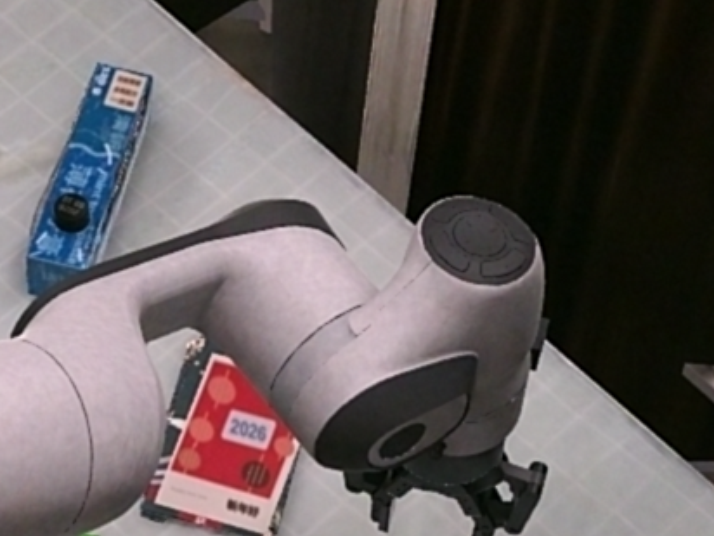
Input: The blue long box located at (x=106, y=127) — depth?
Output: 7.7 ft
Input: What's the camera's distance to the surface at (x=619, y=295)?
Output: 9.1 ft
Input: closer to camera: the surface at (x=323, y=103) or the surface at (x=103, y=354)?
Output: the surface at (x=103, y=354)
